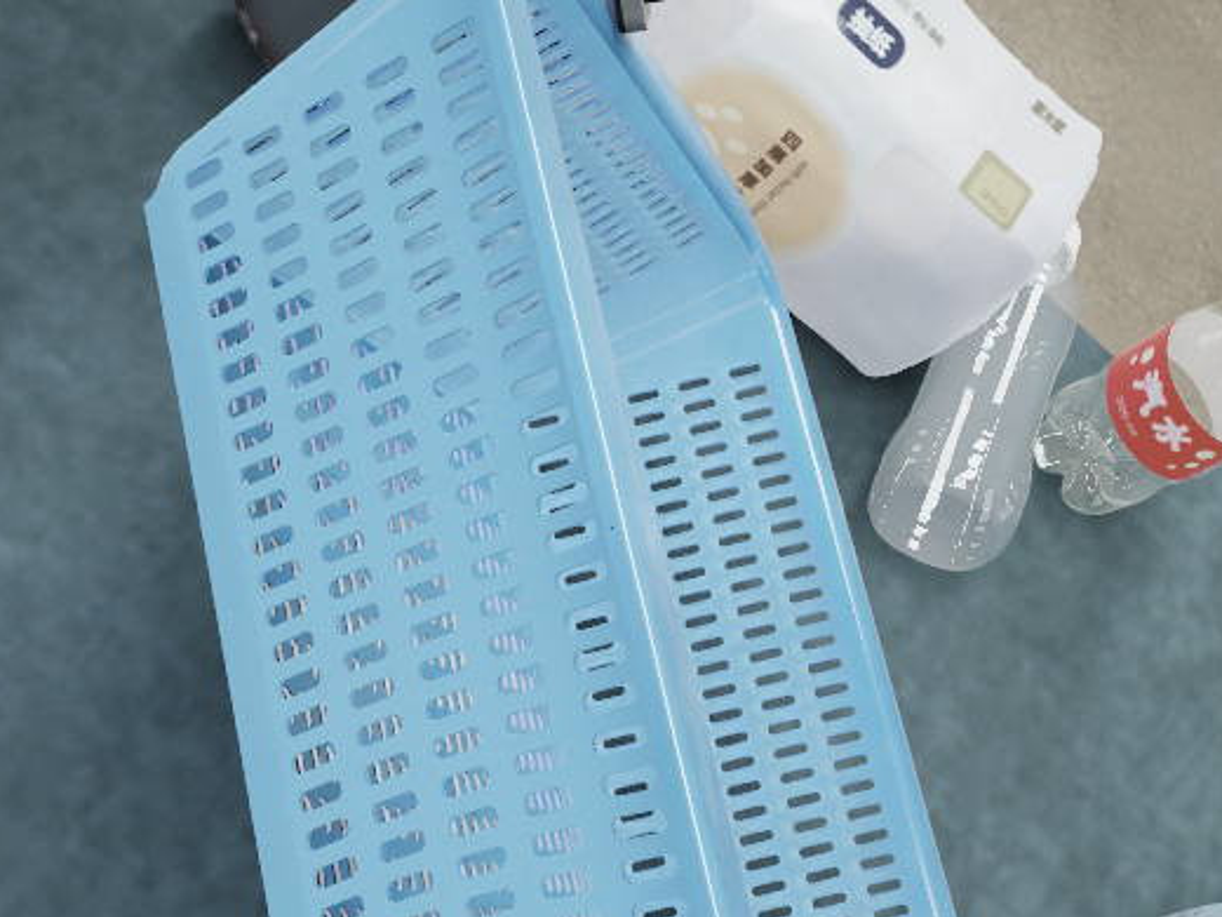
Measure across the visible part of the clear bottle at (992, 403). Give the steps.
True size ≈ 4.8 cm
Endpoints: (925, 378), (1040, 421)
Size in the image = √((1040 − 925)² + (421 − 378)²) = 123 px
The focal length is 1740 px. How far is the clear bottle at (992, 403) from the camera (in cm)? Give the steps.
Depth = focal length × true size ÷ size in the image = 1740 × 4.8 ÷ 123 = 67.9 cm
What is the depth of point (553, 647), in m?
0.31
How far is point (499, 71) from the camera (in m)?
0.31
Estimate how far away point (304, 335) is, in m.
0.43
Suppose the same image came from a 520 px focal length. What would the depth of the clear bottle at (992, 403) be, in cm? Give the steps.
Depth = focal length × true size ÷ size in the image = 520 × 4.8 ÷ 123 = 20.3 cm
